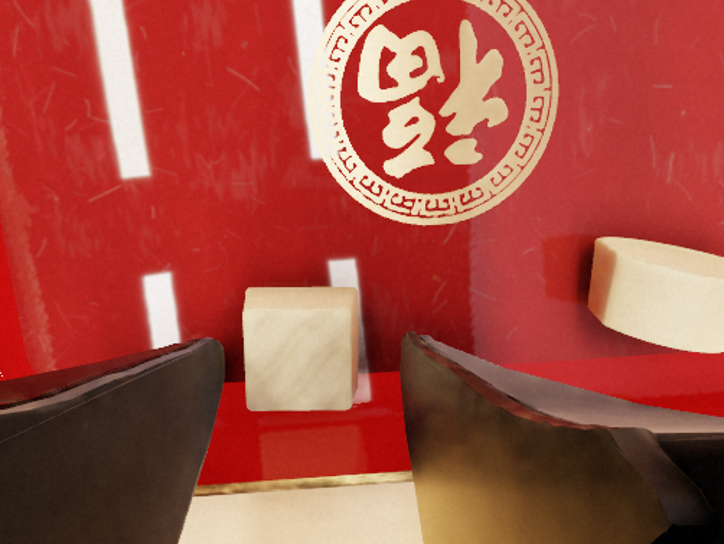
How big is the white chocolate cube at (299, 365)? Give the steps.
True size ≈ 2.7 cm
Edges: (299, 287), (299, 409)
Size in the image = 409 - 287 = 122 px
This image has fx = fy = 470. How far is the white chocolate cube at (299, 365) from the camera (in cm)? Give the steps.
Depth = focal length · true size / size in the image = 470 · 2.7 / 122 = 10.4 cm
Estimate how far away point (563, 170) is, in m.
0.107
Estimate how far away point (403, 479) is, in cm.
10.0
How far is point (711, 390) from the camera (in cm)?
11.6
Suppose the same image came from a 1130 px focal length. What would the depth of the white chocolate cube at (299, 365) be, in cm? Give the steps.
Depth = focal length · true size / size in the image = 1130 · 2.7 / 122 = 25.0 cm
